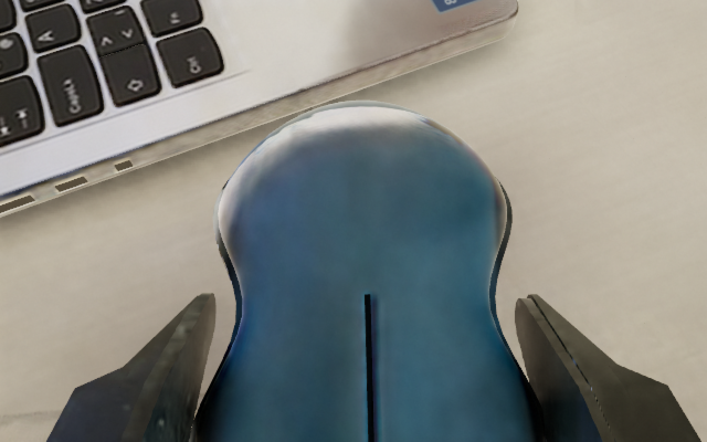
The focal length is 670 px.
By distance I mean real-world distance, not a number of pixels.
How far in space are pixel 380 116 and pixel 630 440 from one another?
65 millimetres

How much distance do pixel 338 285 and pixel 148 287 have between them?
112 mm

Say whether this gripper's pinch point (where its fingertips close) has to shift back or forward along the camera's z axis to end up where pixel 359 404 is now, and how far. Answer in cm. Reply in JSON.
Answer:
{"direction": "back", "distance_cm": 2.9}

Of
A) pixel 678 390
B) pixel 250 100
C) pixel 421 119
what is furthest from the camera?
pixel 250 100

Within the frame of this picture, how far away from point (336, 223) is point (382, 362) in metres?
0.023

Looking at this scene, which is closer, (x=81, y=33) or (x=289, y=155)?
(x=289, y=155)

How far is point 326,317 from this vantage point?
0.333ft

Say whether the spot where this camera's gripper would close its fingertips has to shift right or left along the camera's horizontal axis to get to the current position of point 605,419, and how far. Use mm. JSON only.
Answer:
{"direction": "right", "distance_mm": 31}

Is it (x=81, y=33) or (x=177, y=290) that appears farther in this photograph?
(x=81, y=33)

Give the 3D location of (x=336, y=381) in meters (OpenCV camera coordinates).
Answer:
(-0.003, 0.024, 0.101)

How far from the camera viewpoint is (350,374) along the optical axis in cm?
10.1

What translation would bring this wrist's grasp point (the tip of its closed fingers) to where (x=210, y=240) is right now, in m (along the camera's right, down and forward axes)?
(-0.046, -0.010, 0.075)

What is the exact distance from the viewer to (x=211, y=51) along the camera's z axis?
21.3cm

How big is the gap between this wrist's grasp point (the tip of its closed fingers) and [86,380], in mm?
100

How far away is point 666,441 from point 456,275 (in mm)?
37

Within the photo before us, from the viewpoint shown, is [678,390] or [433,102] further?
[433,102]

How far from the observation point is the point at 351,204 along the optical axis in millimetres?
108

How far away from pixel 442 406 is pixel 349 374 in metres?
0.015

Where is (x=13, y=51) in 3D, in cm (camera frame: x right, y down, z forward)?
(-10.9, -5.4, 21.4)

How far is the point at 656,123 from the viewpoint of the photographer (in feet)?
0.725

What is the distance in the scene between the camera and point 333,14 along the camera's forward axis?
0.721ft

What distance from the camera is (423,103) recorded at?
0.737ft

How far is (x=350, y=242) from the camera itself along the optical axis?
10.5 cm

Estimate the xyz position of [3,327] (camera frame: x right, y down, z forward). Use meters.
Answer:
(-0.101, 0.031, 0.192)

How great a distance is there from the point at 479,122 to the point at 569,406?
0.455 feet

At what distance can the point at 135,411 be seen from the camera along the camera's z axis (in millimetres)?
88

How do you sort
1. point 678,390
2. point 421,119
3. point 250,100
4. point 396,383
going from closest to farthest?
1. point 396,383
2. point 421,119
3. point 678,390
4. point 250,100
